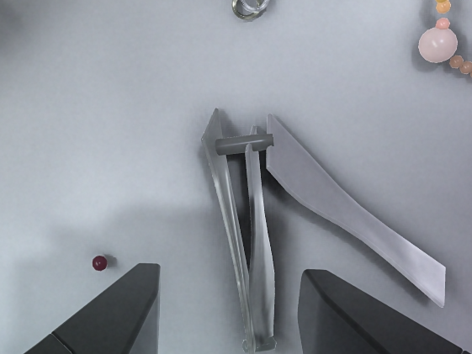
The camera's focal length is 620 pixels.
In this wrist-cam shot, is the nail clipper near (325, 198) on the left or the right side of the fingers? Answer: right
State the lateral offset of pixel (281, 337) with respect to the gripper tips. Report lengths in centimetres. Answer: 1.8 cm right
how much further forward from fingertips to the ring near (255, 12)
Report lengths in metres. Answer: 0.040 m
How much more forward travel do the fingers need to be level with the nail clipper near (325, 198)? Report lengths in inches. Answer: 1.4 in
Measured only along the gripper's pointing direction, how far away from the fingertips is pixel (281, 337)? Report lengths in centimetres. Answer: 4.1 cm
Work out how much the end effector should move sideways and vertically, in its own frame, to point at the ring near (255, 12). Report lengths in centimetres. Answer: 0.7 cm right, 4.6 cm up
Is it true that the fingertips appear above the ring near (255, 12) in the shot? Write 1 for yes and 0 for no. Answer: 0
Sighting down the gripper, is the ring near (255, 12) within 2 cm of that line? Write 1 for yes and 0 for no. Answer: 0
